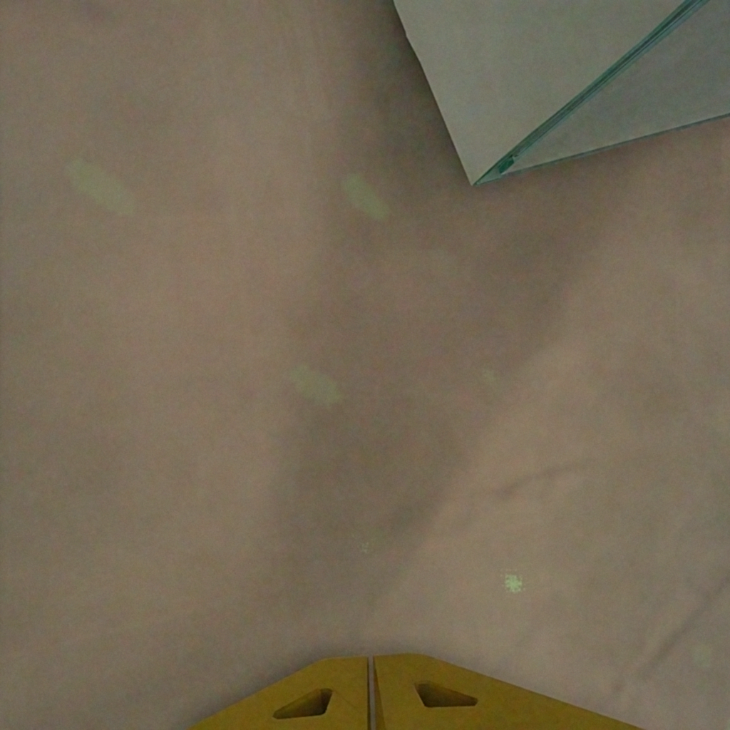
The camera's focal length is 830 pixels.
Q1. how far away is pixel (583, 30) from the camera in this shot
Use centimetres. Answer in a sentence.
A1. In camera coordinates, pixel (583, 30) has a depth of 7 cm.

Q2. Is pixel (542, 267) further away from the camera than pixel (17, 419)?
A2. Yep

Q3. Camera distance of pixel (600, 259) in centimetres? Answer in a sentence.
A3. The photo places pixel (600, 259) at a depth of 12 cm.

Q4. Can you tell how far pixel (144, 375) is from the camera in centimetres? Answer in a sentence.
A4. Pixel (144, 375) sits 9 cm from the camera.

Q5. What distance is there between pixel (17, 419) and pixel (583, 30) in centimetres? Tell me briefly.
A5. Straight-line distance, pixel (17, 419) to pixel (583, 30): 6 cm.

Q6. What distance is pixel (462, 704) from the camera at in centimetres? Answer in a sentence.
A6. From where the picture was taken, pixel (462, 704) is about 8 cm away.

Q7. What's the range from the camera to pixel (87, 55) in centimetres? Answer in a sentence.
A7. The distance from the camera to pixel (87, 55) is 9 cm.

